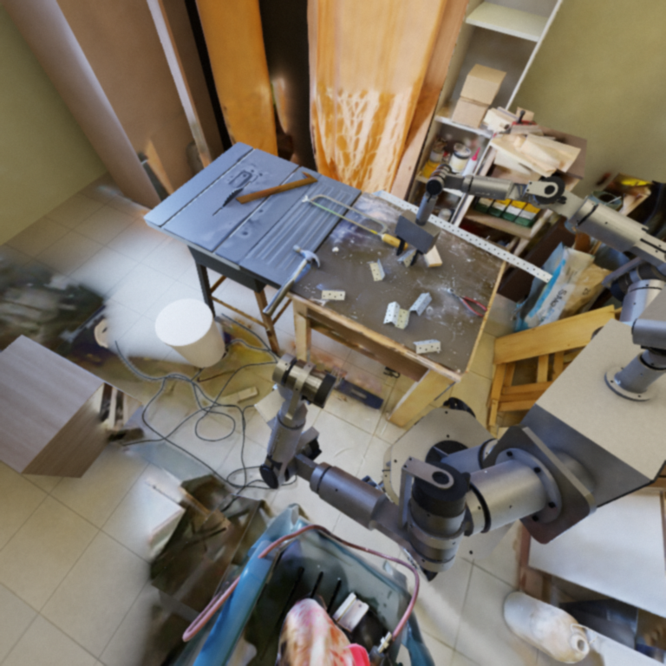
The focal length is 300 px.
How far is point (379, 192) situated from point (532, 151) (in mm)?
775

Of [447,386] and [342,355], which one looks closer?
[447,386]

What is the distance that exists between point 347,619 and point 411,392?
2.449ft

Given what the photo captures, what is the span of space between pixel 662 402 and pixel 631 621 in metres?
1.361

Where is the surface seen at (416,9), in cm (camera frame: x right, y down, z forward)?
(37.7, -145.4, 135.5)

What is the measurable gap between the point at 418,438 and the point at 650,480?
98.0 centimetres

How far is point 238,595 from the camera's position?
72.8 centimetres

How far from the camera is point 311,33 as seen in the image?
5.195ft

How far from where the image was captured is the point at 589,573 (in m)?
1.193

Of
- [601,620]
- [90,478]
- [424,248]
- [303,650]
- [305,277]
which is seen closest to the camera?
[303,650]

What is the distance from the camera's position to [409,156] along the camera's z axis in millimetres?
1838

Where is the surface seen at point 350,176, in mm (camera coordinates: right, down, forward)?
(123, -1079, 2075)

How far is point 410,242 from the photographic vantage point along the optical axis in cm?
106.1

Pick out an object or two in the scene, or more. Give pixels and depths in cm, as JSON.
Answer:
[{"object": "table", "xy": [260, 244], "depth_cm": 116.8}, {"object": "perforated metal angle strip", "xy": [516, 260], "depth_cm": 117.4}, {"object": "white plastic jug", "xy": [536, 631], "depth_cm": 115.0}]

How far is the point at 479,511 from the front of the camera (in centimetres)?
45.3

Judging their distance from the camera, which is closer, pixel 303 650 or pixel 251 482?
pixel 303 650

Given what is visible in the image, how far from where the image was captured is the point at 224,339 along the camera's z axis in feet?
6.258

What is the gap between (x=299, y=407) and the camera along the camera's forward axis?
20.58 inches
